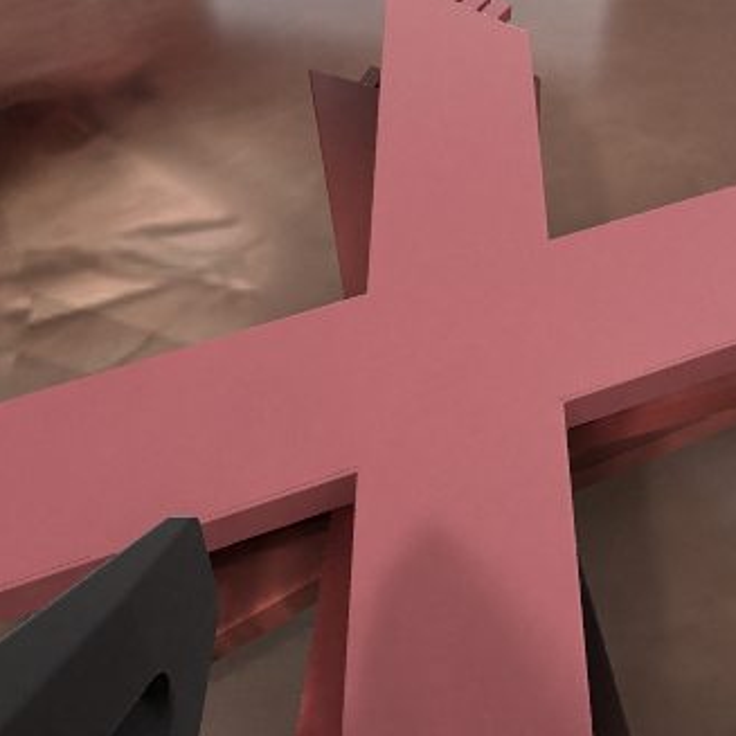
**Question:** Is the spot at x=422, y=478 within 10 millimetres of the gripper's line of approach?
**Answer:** nope

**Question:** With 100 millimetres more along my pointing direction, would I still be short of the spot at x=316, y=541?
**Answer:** nope

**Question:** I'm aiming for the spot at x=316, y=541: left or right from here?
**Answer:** left

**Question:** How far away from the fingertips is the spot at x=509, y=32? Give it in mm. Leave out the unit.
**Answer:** 149

